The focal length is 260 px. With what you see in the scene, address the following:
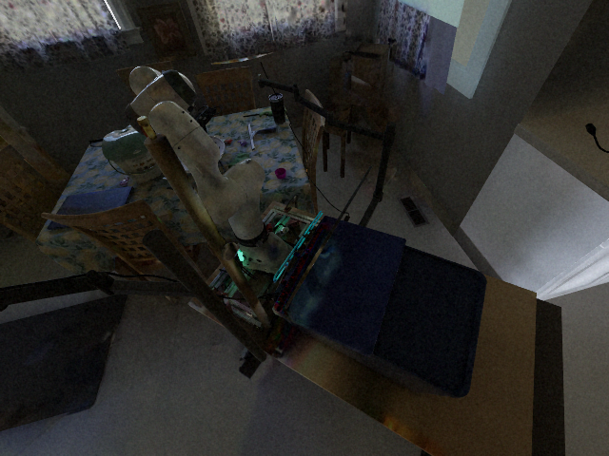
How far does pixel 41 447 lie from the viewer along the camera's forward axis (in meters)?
1.400

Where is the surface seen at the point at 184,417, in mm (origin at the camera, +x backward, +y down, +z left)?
(-1427, 1025, 650)

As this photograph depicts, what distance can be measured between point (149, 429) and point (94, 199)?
1.260m

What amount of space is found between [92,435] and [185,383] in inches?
19.80

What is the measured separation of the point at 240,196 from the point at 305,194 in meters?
0.638

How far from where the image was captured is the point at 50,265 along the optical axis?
2160 mm

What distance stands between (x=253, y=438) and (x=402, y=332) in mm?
1145

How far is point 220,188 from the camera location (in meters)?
0.756

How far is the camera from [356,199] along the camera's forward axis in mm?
2305

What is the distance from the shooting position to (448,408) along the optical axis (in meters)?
0.747

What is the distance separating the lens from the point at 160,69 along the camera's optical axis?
6.963 feet

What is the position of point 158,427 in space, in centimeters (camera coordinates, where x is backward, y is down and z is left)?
(-141.1, 106.4, 78.0)

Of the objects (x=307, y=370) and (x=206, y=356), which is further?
(x=206, y=356)

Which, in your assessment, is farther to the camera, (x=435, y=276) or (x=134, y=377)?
(x=134, y=377)

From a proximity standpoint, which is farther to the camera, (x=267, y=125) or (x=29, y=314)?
(x=29, y=314)

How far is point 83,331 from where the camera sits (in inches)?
69.83

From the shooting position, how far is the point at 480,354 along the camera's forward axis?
824 mm
